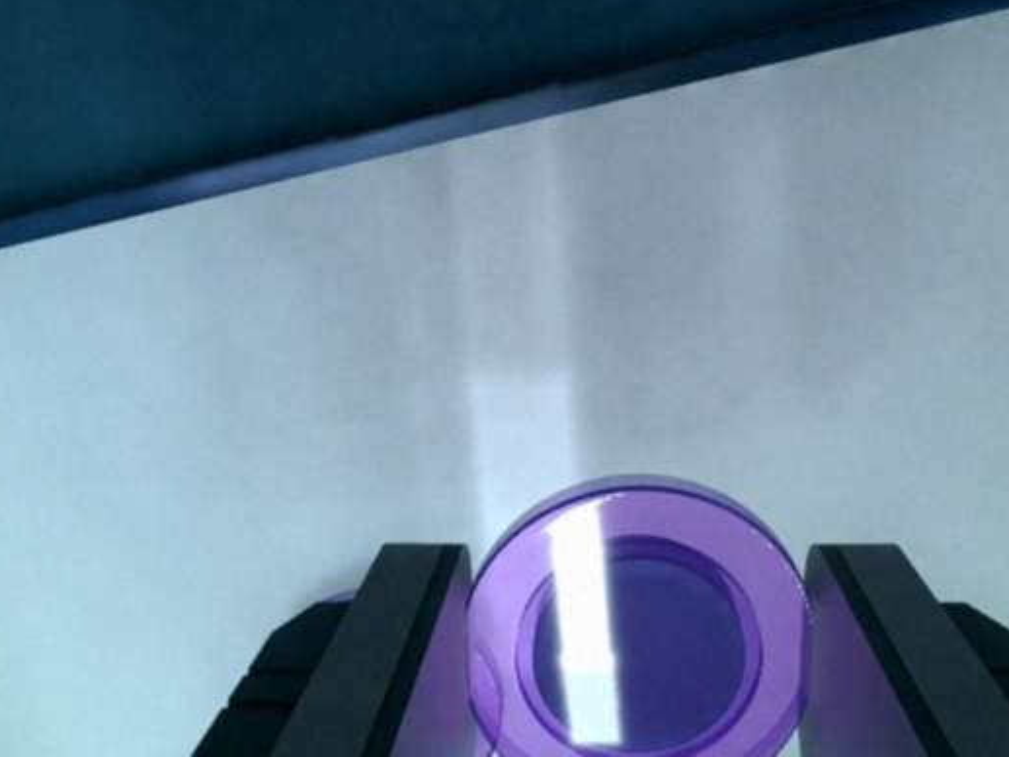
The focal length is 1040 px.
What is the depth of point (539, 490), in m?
0.130
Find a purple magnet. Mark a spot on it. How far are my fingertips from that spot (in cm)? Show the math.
Where the fingertips would meet: at (640, 684), depth ≈ 8.5 cm
Purple magnet: at (600, 646), depth ≈ 8.6 cm
Forward = object depth - fingertip depth = 8.6 - 8.5 = 0.1 cm
Right of the fingertips ≈ -0.3 cm
Down from the fingertips ≈ -0.3 cm
Straight-line distance = √(forward² + right² + down²) = √(0.1² + (-0.3)² + (-0.3)²) = 0.4 cm
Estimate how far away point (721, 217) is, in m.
0.122
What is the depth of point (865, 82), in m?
0.119
